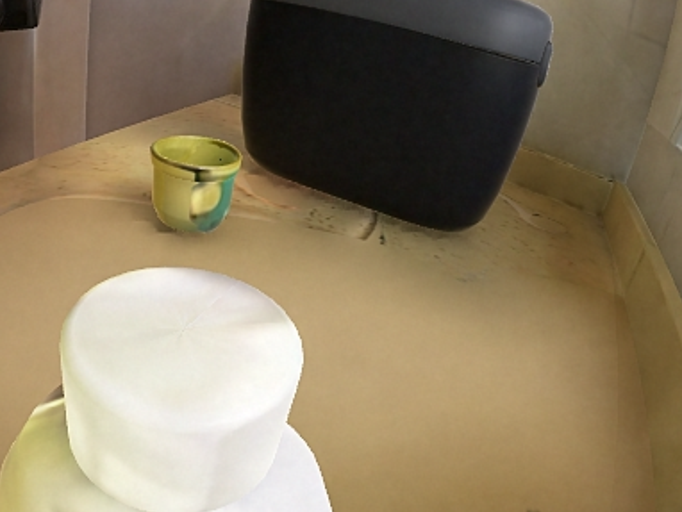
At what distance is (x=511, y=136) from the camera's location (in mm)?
431

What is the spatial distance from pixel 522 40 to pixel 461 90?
6.6 cm

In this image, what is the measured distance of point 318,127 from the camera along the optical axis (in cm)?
45.8

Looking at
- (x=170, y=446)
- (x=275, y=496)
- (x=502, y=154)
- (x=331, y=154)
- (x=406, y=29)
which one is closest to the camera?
(x=170, y=446)

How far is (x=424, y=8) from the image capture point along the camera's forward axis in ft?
1.266

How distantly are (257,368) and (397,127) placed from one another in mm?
386

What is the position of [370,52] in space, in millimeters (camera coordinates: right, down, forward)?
(29, -162, 410)

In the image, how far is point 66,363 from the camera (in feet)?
0.205

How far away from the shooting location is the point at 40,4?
0.513 meters

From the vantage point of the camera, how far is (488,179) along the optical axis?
0.449 meters

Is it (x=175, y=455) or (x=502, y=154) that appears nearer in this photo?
(x=175, y=455)

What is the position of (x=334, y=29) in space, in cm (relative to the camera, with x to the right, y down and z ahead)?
(0.1, -18.4, 41.1)

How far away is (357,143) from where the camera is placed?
1.486 ft

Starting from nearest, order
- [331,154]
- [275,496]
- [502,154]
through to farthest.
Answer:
[275,496] < [502,154] < [331,154]

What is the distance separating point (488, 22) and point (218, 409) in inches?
15.63

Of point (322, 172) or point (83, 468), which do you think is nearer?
point (83, 468)

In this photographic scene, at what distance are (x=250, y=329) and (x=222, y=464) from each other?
21mm

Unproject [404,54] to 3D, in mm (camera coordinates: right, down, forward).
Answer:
(55, -157, 402)

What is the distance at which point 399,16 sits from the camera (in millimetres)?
394

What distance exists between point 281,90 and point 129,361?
1.385ft

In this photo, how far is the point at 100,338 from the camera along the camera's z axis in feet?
0.220

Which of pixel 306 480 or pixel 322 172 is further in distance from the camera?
pixel 322 172

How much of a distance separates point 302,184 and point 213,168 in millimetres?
154
